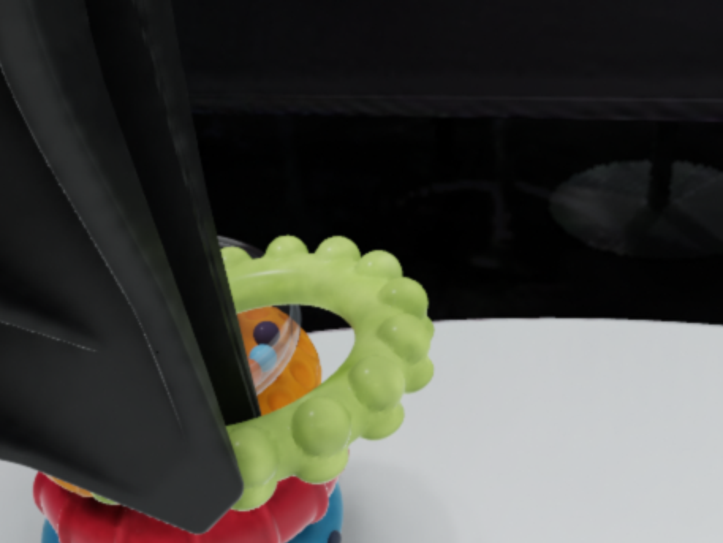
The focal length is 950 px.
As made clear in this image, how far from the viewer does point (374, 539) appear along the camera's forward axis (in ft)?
1.010

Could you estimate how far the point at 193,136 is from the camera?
131mm

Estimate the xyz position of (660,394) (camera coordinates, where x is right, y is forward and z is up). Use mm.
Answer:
(114, 365, -48)

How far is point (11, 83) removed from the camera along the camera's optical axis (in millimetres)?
89

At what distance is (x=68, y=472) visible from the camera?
0.128 m

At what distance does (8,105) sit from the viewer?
0.101 m

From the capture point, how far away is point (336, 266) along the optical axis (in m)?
0.176

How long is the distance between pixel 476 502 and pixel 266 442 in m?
0.199

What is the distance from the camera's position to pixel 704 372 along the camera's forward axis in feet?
1.232

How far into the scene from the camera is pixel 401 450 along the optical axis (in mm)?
346

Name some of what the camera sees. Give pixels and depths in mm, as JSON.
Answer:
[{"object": "light green ring", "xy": [380, 385], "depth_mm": 141}]

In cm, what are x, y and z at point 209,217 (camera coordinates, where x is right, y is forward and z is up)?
(-2.1, 13.4, 0.7)
